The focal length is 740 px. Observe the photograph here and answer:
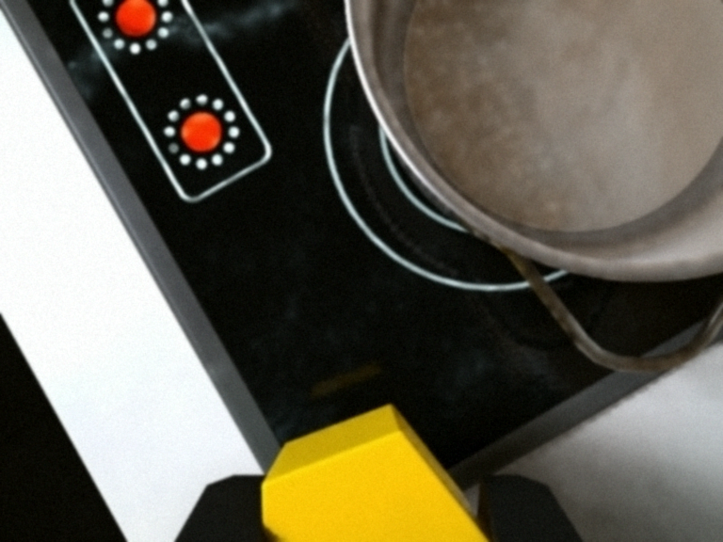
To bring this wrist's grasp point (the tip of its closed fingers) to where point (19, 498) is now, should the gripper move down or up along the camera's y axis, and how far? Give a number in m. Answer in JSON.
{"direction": "down", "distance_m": 0.186}

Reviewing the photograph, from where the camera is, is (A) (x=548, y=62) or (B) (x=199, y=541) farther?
(A) (x=548, y=62)

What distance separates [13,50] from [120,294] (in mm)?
75

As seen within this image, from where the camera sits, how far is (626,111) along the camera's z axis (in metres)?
0.202

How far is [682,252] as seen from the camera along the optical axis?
16.8cm

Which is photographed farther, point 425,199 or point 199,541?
point 425,199

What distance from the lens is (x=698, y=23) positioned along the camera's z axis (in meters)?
0.203

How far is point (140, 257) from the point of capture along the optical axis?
0.675 ft

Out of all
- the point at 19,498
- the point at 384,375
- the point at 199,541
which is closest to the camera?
the point at 199,541

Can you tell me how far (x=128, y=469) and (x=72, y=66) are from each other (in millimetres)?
112

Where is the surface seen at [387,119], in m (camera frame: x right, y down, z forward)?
(0.005, -0.031, 0.149)

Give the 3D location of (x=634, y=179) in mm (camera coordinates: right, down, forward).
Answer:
(74, -25, 201)

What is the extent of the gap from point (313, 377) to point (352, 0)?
3.86 inches

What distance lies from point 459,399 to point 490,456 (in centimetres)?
1.7

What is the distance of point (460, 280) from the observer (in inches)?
7.93

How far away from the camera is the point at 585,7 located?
0.667 ft

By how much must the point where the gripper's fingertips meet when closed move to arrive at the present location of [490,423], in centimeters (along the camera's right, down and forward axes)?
(3.2, -0.4, 5.6)

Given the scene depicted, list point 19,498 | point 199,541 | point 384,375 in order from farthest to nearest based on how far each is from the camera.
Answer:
point 19,498
point 384,375
point 199,541

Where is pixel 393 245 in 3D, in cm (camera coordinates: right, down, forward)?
(0.9, -0.7, 20.2)

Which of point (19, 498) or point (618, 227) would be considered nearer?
point (618, 227)

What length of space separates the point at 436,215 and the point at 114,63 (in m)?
0.098

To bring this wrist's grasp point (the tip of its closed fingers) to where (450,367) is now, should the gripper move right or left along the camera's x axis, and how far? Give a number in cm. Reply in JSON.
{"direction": "right", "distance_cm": 2.1}

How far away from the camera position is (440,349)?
0.201 m

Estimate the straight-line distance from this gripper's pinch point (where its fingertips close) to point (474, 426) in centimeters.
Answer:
6.3

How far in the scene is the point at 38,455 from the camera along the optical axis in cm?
75.6

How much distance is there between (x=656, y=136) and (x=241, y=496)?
0.146 meters

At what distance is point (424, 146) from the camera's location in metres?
0.201
